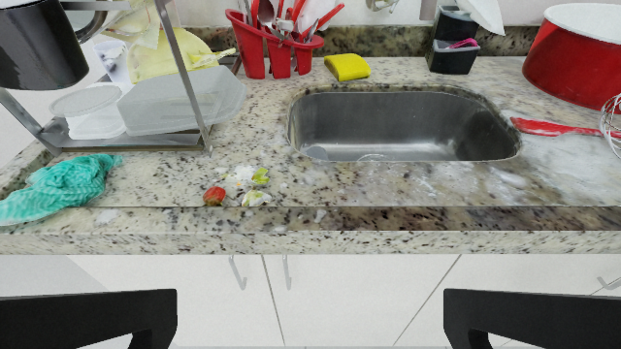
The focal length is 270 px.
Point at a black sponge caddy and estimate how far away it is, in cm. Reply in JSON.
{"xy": [450, 22], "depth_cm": 65.4}
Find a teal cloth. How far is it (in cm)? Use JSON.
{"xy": [46, 186], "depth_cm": 35.9}
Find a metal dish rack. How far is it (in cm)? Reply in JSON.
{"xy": [53, 142], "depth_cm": 45.3}
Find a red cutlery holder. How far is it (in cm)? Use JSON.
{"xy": [253, 68], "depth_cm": 65.1}
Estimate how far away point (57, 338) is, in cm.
5.0
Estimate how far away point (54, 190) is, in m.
0.359
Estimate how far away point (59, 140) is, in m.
0.462
